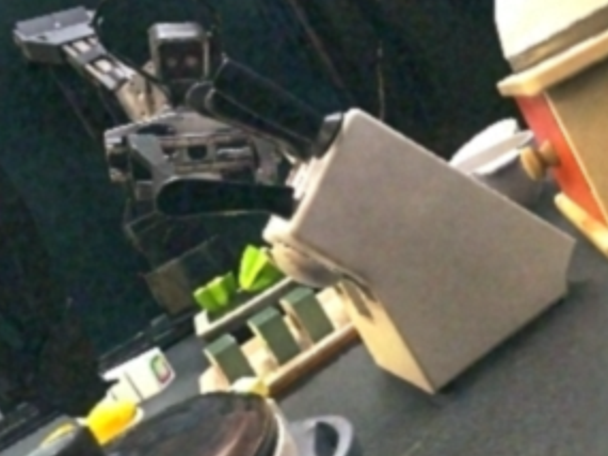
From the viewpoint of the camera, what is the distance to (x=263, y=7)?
1066mm

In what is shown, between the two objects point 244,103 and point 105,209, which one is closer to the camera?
point 244,103

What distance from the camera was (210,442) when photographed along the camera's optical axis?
15.3 centimetres

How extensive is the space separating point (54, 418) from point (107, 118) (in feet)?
1.365

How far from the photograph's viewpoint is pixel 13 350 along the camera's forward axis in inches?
5.57

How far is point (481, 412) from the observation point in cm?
22.2

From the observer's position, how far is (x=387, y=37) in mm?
882

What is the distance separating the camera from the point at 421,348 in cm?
24.2

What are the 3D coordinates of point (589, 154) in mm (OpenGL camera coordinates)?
(148, 38, -265)

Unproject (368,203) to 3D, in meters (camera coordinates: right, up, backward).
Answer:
(0.029, 0.011, -0.240)

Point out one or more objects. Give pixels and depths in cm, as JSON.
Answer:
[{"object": "black handled utensil", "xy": [278, 107], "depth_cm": 23.6}, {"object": "knife block", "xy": [451, 314], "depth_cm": 24.6}]

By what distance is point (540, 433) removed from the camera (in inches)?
7.41

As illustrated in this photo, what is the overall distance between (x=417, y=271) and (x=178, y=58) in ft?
1.163

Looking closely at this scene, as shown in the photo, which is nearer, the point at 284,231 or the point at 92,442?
the point at 92,442

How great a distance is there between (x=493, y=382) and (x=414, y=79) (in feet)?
2.353

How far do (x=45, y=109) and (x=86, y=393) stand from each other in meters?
0.957

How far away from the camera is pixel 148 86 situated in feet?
2.115

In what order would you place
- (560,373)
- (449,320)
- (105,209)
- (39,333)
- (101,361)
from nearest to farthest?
(39,333), (560,373), (449,320), (101,361), (105,209)
